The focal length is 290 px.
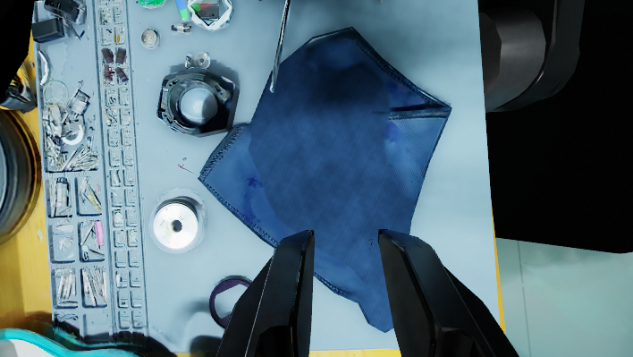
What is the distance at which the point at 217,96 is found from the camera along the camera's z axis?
176 mm

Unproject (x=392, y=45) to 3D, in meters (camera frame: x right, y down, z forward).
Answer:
(0.047, -0.084, 0.186)

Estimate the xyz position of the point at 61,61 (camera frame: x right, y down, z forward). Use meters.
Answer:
(-0.169, -0.077, 0.189)

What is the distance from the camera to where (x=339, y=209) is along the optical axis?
183 mm

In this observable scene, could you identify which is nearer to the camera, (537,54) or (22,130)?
(22,130)

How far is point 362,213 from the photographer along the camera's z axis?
18.2 centimetres

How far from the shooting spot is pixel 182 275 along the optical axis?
0.622 ft

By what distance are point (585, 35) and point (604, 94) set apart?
10.0 cm

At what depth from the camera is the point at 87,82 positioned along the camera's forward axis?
18.8 cm

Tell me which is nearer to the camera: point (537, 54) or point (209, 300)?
point (209, 300)

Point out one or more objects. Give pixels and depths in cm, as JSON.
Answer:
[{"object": "black watch case", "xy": [215, 99], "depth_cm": 18.4}, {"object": "dark purple ring", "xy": [212, 309], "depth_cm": 18.7}, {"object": "metal tweezers", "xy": [273, 84], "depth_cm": 13.9}, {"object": "silver round metal block", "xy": [173, 241], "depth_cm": 18.0}]

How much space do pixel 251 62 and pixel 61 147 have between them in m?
0.137

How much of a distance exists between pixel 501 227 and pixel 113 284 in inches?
20.96

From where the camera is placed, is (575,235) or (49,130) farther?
(575,235)

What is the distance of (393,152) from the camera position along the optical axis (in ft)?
0.597

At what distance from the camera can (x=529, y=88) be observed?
0.852 ft

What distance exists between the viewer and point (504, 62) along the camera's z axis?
24.4cm

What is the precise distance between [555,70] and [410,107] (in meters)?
0.173
